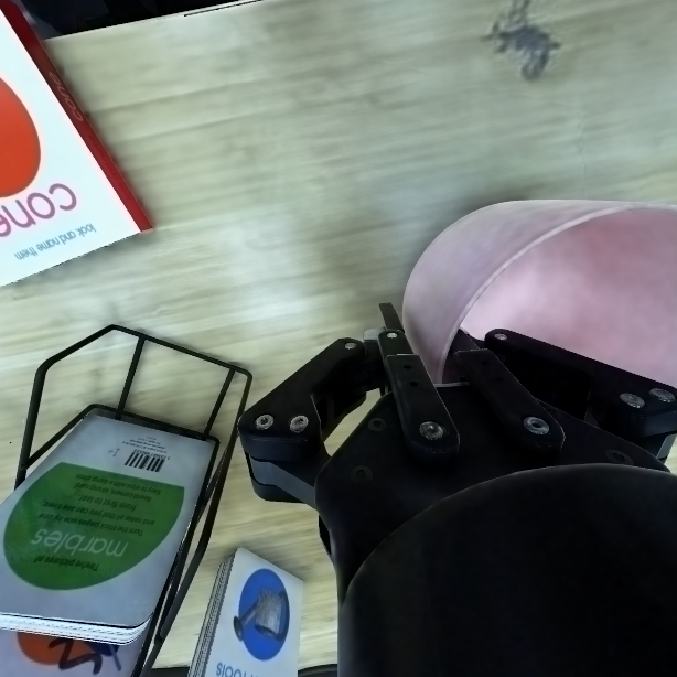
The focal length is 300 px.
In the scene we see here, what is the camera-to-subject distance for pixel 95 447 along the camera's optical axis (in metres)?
0.20

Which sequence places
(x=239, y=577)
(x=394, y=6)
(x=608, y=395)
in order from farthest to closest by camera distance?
(x=239, y=577) → (x=394, y=6) → (x=608, y=395)

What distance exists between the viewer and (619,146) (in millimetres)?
154

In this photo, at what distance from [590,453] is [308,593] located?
15.12 inches

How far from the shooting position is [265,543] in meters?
0.31

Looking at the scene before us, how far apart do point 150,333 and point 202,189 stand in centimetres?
9.9

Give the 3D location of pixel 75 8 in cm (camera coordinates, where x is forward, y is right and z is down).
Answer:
(21.9, -21.3, -27.0)

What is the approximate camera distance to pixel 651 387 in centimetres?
8.8

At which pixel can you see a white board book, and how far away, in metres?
(24, 217), 0.148 metres

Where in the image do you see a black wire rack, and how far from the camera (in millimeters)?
(203, 500), 200 millimeters

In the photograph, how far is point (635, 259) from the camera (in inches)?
5.52

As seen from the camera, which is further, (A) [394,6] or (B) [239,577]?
(B) [239,577]

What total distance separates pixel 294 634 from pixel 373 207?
0.37 meters

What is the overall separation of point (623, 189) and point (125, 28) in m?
0.28

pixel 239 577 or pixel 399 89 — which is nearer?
pixel 399 89

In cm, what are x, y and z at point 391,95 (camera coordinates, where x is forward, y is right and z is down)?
(13.8, 2.7, -12.6)

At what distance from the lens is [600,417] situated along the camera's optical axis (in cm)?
9.0

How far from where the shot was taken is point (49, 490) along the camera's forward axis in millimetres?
180

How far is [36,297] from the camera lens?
0.18 m
